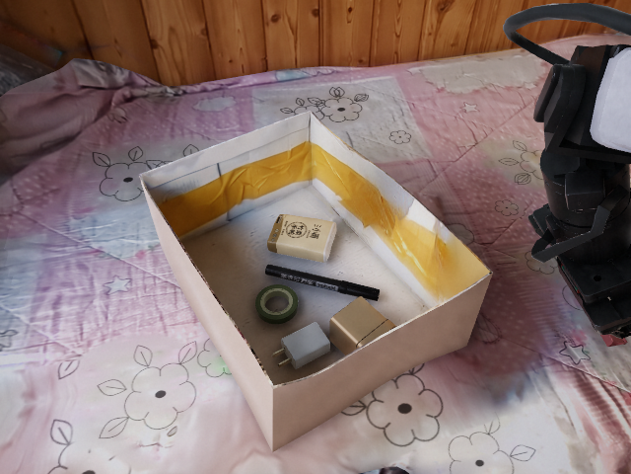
The z-distance from the camera to the cream tissue pack @ (x=294, y=241) is 24.8 in.
Judging by eye, the green tape roll @ (x=270, y=291) is 23.6 in from the camera.
The phone charger @ (x=304, y=353) is at a depth of 21.0 in.
Weighing point (x=323, y=258) against the gold box @ (x=363, y=314) for camera distance, the nearer is the gold box @ (x=363, y=314).
The Euclidean distance from the gold box @ (x=363, y=314) to the green tape roll @ (x=270, y=291) measures 4.7 in.
